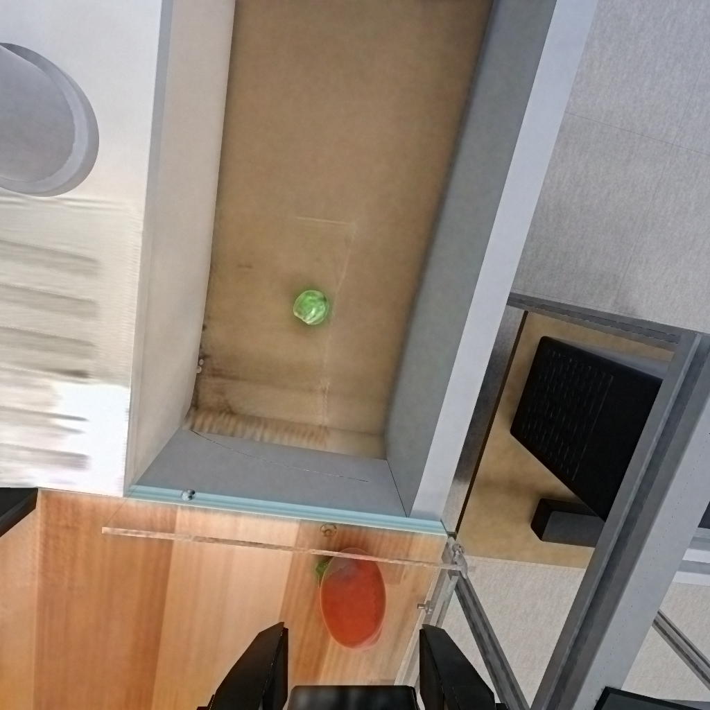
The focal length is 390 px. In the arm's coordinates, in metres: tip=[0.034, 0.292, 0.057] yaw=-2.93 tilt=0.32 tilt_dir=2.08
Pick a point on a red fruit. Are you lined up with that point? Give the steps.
Red fruit: at (361, 616)
Going straight down, the gripper lands at: (348, 595)
Error right in the image ≈ 0.005 m
Error up in the image ≈ -0.005 m
Image right, in the arm's axes = (cos(yaw), sin(yaw)) = (cos(-2.93), sin(-2.93)) = (-0.978, -0.210)
Image up, in the arm's axes = (-sin(yaw), cos(yaw)) = (0.210, -0.978)
Move = error right × image right + error up × image up = 0.005 × (-0.978, -0.210) + (-0.005) × (0.210, -0.978) = (-0.006, 0.004) m
Goal = tip + move = (0.034, 0.292) + (-0.006, 0.004) = (0.028, 0.296) m
Length of the move = √((-0.006)² + 0.004²) = 0.007 m
Lined up (within 0.02 m)? 0.007 < 0.02, so yes
